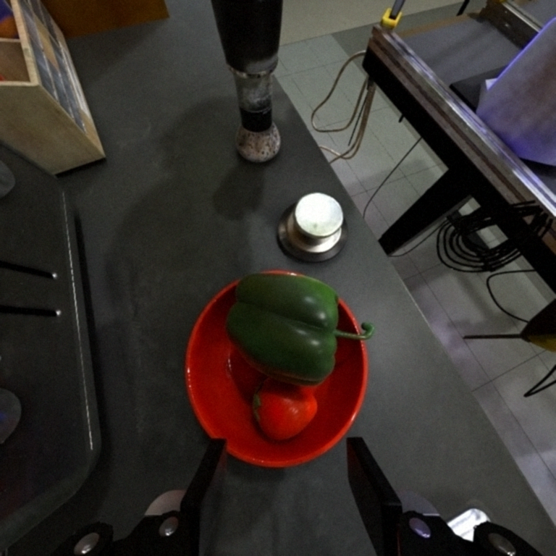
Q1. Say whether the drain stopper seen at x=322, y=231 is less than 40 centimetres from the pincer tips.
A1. yes

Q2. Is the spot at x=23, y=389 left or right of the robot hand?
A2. It's left for the spot at x=23, y=389.

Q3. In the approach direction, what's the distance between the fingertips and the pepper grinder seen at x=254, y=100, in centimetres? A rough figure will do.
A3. Approximately 7 centimetres.

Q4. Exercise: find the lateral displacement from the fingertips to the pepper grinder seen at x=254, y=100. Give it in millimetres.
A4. 29 millimetres to the left to line up with the pepper grinder seen at x=254, y=100.

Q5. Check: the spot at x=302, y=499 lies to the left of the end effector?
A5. no

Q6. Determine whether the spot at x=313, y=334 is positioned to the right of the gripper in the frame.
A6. yes

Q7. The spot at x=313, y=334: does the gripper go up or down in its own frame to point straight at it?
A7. In the tool frame, the vertical direction toward the spot at x=313, y=334 is up.

